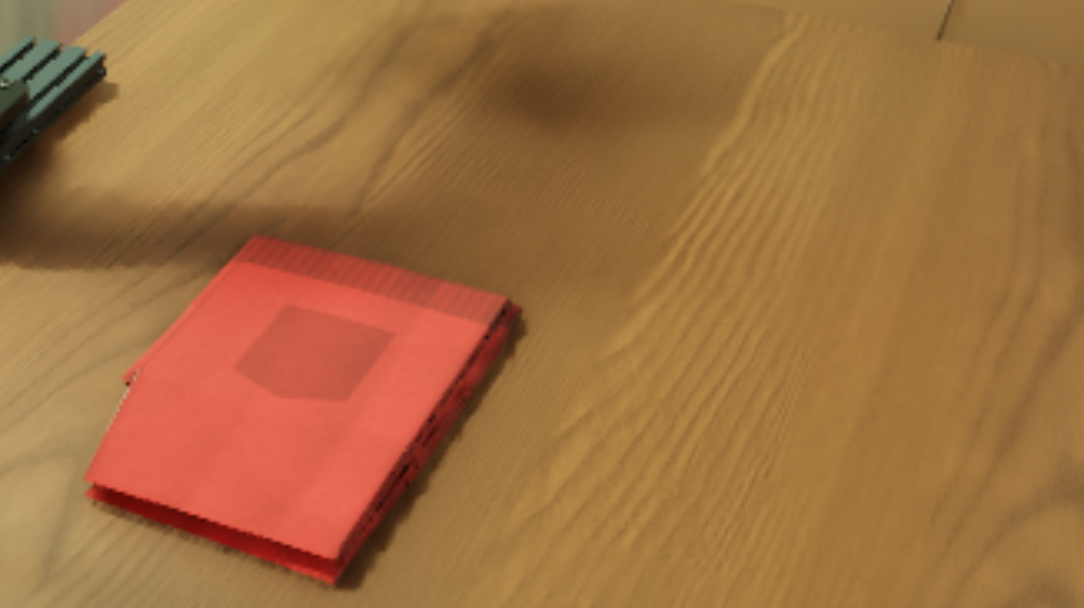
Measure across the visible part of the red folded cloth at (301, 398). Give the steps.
True size ≈ 16.3 cm
Edge pixels: (153, 345), (435, 446)
Size in pixels = √((435 − 153)² + (446 − 345)²) = 300 px
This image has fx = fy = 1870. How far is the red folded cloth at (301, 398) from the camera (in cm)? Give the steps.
Depth = focal length × true size / size in pixels = 1870 × 16.3 / 300 = 101.6 cm
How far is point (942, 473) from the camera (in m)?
0.95
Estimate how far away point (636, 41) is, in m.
1.35
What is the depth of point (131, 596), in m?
0.86
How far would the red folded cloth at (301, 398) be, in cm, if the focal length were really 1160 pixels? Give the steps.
Depth = focal length × true size / size in pixels = 1160 × 16.3 / 300 = 63.0 cm
